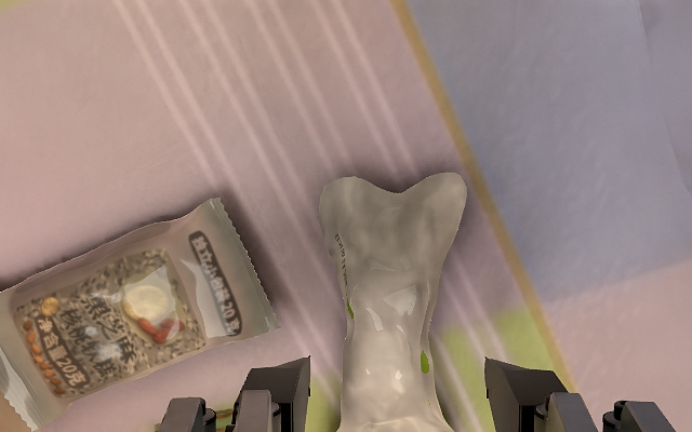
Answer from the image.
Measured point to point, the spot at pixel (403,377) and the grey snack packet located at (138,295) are 8.0 centimeters apart.
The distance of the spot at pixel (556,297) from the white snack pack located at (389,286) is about 5.6 centimeters.
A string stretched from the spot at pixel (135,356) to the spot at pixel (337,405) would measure 6.8 centimeters.
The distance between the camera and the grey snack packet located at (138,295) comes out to 23.0 centimeters.
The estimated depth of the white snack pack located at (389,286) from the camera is 22.8 centimeters.
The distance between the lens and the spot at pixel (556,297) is 24.7 centimeters.
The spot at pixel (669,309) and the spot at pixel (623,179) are 4.5 centimeters apart.
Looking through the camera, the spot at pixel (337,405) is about 26.1 centimeters away.
